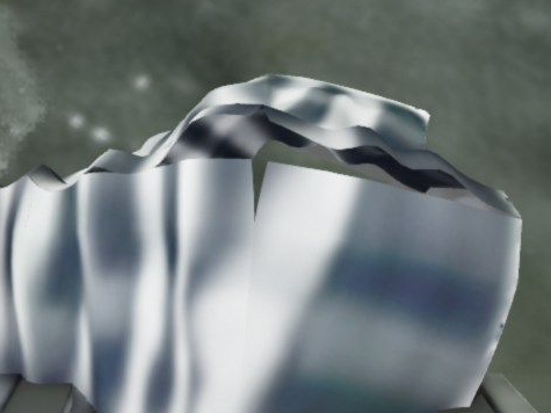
Taking depth into account, what's the distance between point (510, 287) and point (295, 299)?
a: 0.7 cm b: 3.0 cm c: 0.3 cm d: 1.4 cm
Answer: b
How far are point (452, 353) and point (214, 93) from each other?
a: 4.2 cm b: 2.0 cm c: 8.5 cm d: 17.3 cm
Answer: c
Distance of point (310, 274) from camera < 20 cm?
a: No b: Yes
Answer: b
What is the distance between the camera and point (295, 299)?
a: 73.3 cm b: 19.7 cm c: 38.0 cm d: 10.2 cm
Answer: d
How much is the distance from point (310, 274) to point (319, 214)?
Answer: 0.8 cm.
